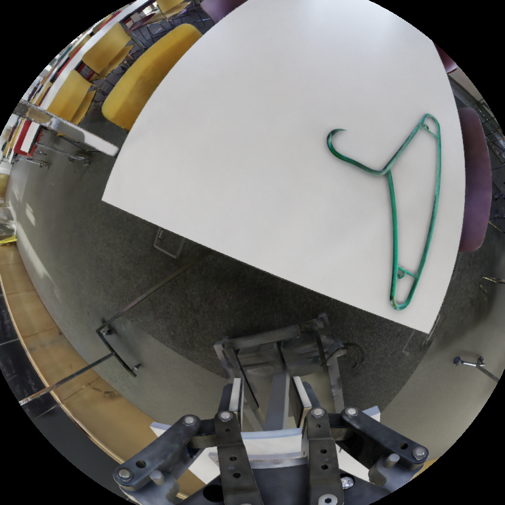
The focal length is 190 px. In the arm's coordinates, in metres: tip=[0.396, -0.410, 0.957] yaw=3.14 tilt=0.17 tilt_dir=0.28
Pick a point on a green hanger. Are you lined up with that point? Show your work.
Green hanger: at (361, 166)
Going straight down, the gripper lands at: (282, 266)
Gap right in the picture ≈ 0.136 m
Gap up in the picture ≈ 0.228 m
Picture right, in the arm's axes = (cos(yaw), sin(yaw)) = (cos(3.14), sin(3.14)) = (-1.000, 0.002)
Picture up, in the arm's axes = (-sin(yaw), cos(yaw)) = (-0.002, -1.000)
Move = gap right · picture right + gap up · picture up = 0.136 · (-1.000, 0.002) + 0.228 · (-0.002, -1.000) = (-0.136, -0.228) m
Goal = tip + move = (0.396, -0.410) + (-0.136, -0.228) = (0.260, -0.638) m
Length of the move = √((-0.136)² + (-0.228)²) = 0.265 m
Lined up (within 0.02 m)? 0.265 ≥ 0.02, so no
